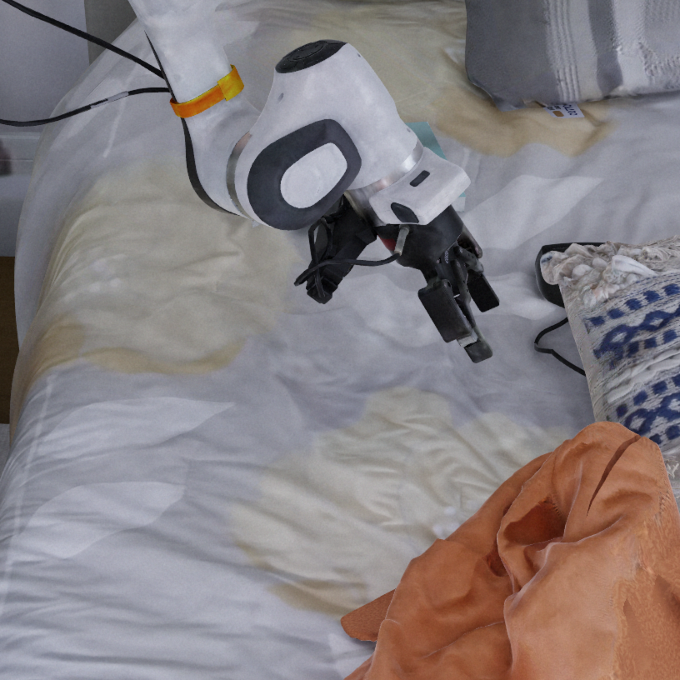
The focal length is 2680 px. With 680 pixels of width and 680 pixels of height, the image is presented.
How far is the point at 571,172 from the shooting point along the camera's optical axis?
9.736ft

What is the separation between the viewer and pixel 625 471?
2272mm

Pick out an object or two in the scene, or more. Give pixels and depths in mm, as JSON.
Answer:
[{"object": "orange blanket", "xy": [625, 647], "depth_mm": 2161}]

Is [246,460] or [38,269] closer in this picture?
[246,460]

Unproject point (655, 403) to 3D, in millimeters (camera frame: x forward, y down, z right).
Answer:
(2459, 59, 290)

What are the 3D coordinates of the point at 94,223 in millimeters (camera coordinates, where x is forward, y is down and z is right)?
(2881, -125, -264)

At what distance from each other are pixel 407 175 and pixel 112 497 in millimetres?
407

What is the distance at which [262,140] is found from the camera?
8.037 ft

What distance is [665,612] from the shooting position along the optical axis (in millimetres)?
2206

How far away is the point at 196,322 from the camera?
2.705 meters

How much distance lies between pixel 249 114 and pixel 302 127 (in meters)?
0.107

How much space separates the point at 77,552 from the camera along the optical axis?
2427 millimetres

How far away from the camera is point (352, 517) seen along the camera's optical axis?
2.469 meters

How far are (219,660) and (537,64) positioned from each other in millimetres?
1003

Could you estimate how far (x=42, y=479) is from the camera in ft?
8.276

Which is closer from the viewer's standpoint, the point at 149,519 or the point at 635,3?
the point at 149,519

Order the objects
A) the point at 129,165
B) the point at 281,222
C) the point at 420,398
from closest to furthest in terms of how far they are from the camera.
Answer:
the point at 281,222
the point at 420,398
the point at 129,165

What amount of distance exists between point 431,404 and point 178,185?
0.473 metres
